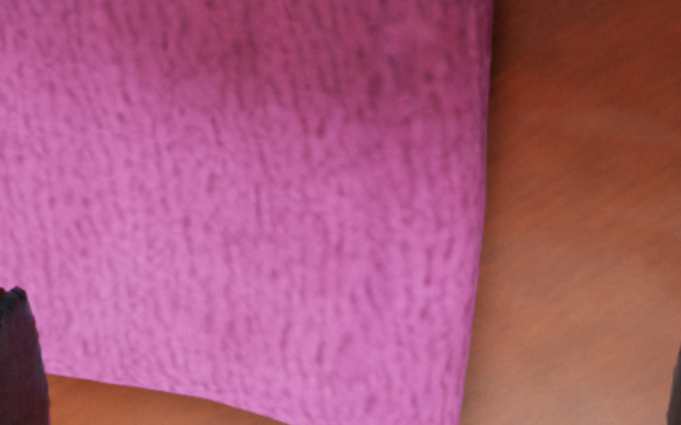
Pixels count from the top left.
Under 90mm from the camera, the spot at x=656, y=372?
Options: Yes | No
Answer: No
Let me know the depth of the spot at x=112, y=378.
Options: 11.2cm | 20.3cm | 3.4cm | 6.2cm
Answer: 20.3cm
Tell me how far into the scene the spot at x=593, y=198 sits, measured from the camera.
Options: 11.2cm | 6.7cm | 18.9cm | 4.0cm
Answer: 18.9cm
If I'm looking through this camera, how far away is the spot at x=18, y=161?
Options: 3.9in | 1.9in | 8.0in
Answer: 8.0in
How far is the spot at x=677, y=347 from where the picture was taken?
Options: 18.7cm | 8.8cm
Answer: 18.7cm
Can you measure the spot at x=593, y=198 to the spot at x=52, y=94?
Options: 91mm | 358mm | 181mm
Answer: 91mm
